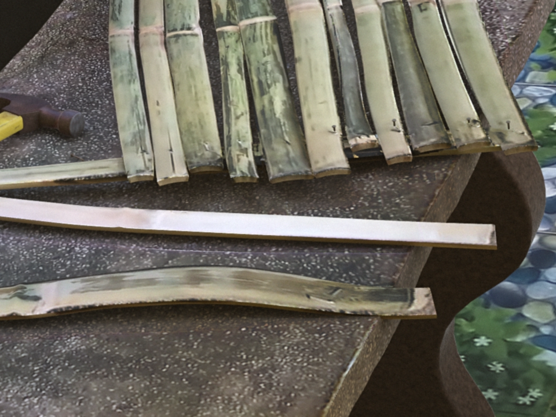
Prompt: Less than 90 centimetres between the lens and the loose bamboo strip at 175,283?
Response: nope

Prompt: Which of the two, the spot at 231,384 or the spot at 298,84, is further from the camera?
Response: the spot at 298,84

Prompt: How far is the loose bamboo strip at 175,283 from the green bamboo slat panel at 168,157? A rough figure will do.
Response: 20 centimetres

